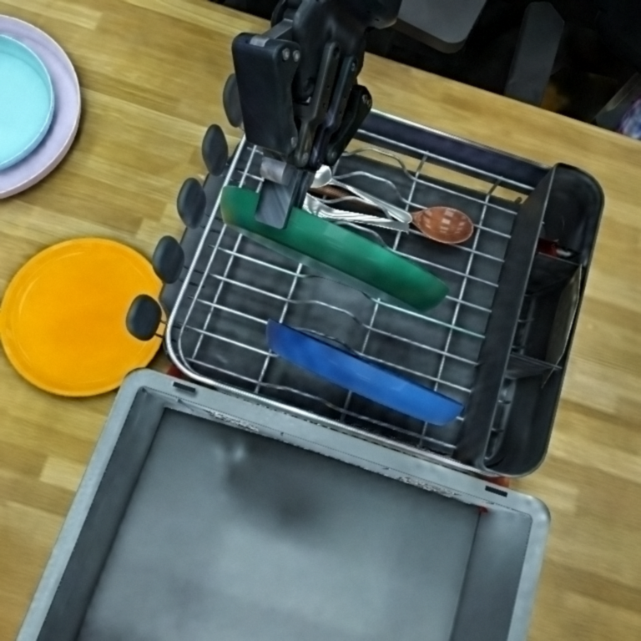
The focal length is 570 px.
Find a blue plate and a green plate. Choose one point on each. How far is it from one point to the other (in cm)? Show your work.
Blue plate: pixel (328, 362), depth ≈ 41.3 cm
Green plate: pixel (350, 247), depth ≈ 34.0 cm
Offset in the image plane ≈ 7.6 cm
Depth offset = 41.3 - 34.0 = 7.3 cm
Distance = √(offset in the image plane² + depth offset²) = √(7.6² + 7.3²) = 10.5 cm
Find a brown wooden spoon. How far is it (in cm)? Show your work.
Location: (449, 232)
Opposite edges: (415, 225), (473, 225)
Apparent span = 473 - 415 = 58 px
Physical span ≈ 6.3 cm
Depth = focal length · physical span / apparent span = 570 · 6.3 / 58 = 61.9 cm
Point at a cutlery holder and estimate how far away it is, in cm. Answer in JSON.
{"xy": [526, 371], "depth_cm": 54.5}
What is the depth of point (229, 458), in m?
0.60
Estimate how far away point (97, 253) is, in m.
0.64
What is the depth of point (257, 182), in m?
0.66
